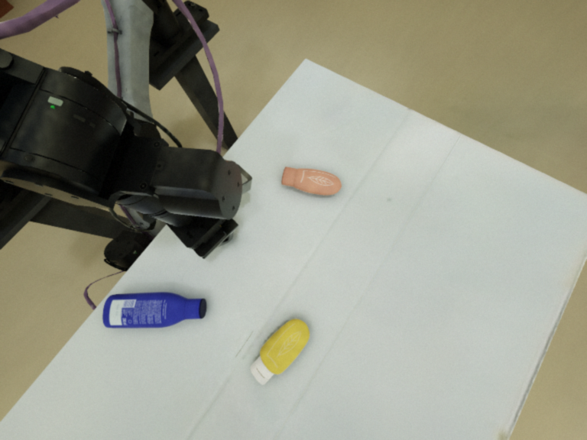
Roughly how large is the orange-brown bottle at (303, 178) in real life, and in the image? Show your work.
Real span ≈ 10.3 cm
Endpoints: (282, 175), (341, 186)
Apparent span = √((341 - 282)² + (186 - 175)²) = 60 px
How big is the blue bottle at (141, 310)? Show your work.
Real span ≈ 15.8 cm
Endpoints: (103, 310), (206, 310)
Apparent span = 206 - 103 = 103 px
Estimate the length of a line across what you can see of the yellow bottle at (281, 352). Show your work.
Real span ≈ 4.5 cm
Endpoints: (268, 339), (291, 362)
Apparent span = √((291 - 268)² + (362 - 339)²) = 33 px
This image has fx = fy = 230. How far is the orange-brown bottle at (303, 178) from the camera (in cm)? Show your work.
Distance = focal length × real span / apparent span = 230 × 10.3 / 60 = 39.5 cm
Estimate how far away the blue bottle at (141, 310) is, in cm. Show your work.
Distance = focal length × real span / apparent span = 230 × 15.8 / 103 = 35.3 cm
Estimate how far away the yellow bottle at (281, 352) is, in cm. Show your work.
Distance = focal length × real span / apparent span = 230 × 4.5 / 33 = 31.4 cm
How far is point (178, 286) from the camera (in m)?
0.383
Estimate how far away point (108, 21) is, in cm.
38.1
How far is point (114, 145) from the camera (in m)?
0.173
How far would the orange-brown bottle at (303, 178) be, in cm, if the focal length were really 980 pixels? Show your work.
Distance = focal length × real span / apparent span = 980 × 10.3 / 60 = 168.2 cm
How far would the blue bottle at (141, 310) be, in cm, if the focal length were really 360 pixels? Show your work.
Distance = focal length × real span / apparent span = 360 × 15.8 / 103 = 55.2 cm
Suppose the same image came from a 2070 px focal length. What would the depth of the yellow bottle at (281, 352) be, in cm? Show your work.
Distance = focal length × real span / apparent span = 2070 × 4.5 / 33 = 282.3 cm
